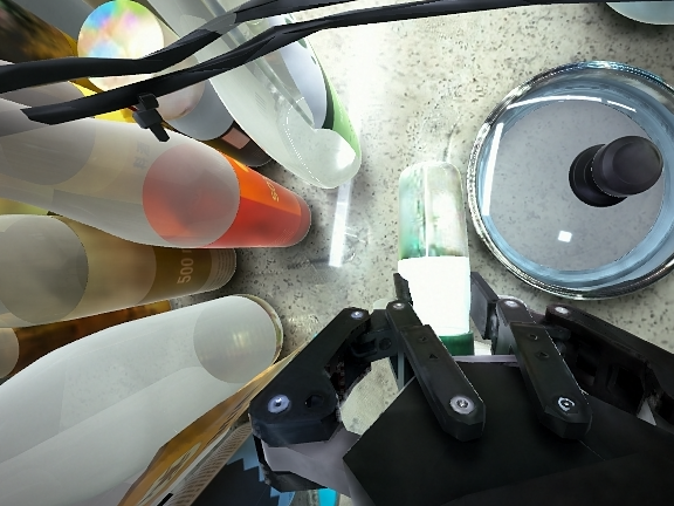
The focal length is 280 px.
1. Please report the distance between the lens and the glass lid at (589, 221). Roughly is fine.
roughly 8 inches
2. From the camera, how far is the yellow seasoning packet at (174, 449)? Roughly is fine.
roughly 6 inches
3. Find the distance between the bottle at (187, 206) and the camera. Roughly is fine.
roughly 5 inches
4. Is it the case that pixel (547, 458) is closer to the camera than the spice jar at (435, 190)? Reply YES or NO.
YES
